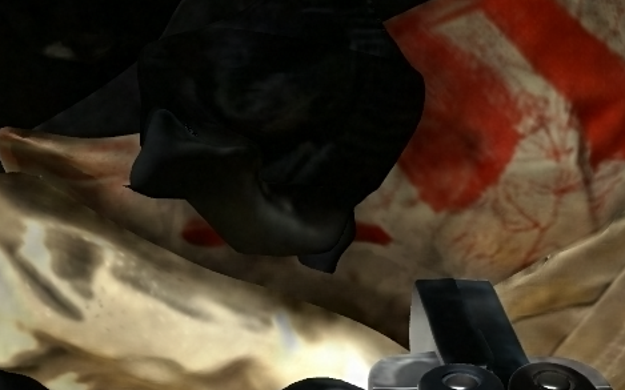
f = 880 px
> is pixel column 423, row 218 more distant from the lens than the dark crumpled cloth seen at column 331, row 83
True or false?
True
> Please estimate how far pixel column 132, row 113 lies from the dark crumpled cloth seen at column 331, row 83.
12 cm
> Work out how far pixel column 351, row 354 is from the camera's viewpoint.
26 cm
